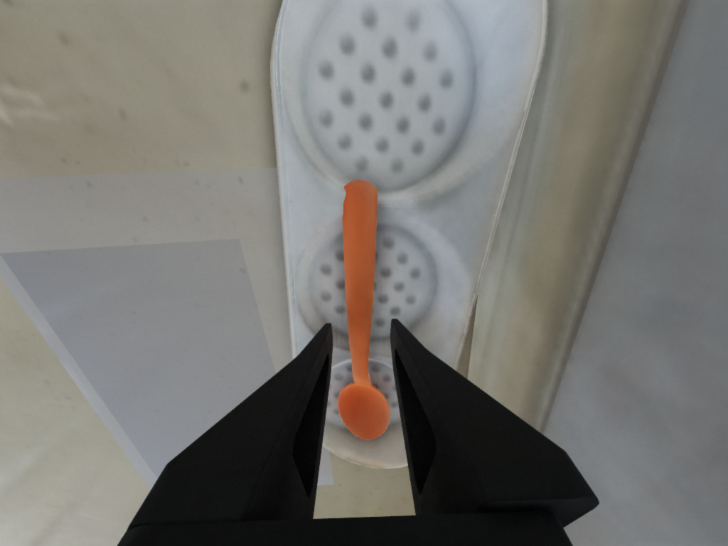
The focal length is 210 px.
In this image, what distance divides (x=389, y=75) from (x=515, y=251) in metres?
0.10

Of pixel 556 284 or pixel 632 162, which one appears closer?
pixel 632 162

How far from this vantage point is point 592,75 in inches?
2.55

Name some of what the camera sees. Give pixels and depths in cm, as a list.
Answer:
- orange spoon (367, 417): 15.6 cm
- flat grey rectangular sheet (124, 333): 12.3 cm

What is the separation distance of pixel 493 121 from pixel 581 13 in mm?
33

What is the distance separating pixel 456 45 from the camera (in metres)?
0.09

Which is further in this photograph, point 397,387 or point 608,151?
point 397,387

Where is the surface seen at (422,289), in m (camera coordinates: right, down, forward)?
(0.035, 0.010, 0.127)

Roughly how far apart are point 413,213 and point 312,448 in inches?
4.12

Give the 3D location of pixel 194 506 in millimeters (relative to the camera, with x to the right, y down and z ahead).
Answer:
(-27, 38, 35)

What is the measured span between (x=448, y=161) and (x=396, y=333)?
0.08m

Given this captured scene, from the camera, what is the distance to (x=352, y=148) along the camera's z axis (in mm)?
100

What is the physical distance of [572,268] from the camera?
7.6 centimetres

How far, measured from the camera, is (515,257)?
105 millimetres

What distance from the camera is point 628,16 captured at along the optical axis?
2.18 inches

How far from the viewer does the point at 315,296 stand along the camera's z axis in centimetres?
12.7

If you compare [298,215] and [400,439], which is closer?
[298,215]

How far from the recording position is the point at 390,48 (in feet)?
0.29
